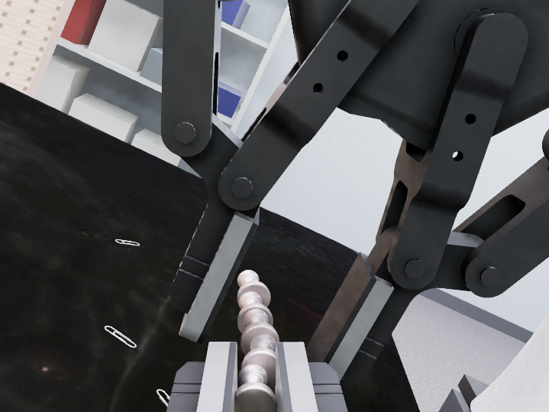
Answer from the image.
Input: For the surface at (x=207, y=134) and the surface at (x=267, y=304), which is farther from the camera?
Output: The surface at (x=267, y=304), by depth.
Input: For the surface at (x=222, y=240) and the surface at (x=51, y=279), which is farther from the camera?
Output: The surface at (x=51, y=279), by depth.
Input: For the surface at (x=64, y=177) and the surface at (x=387, y=280), which is farther from the camera?
Output: The surface at (x=64, y=177), by depth.
Input: Tell me the distance from the viewpoint to the surface at (x=33, y=123). Give it in inches.
Output: I'd estimate 35.1 inches.
Input: How far is the surface at (x=207, y=134) from the surface at (x=222, y=240), in inches?
Output: Around 1.1 inches, point to point.
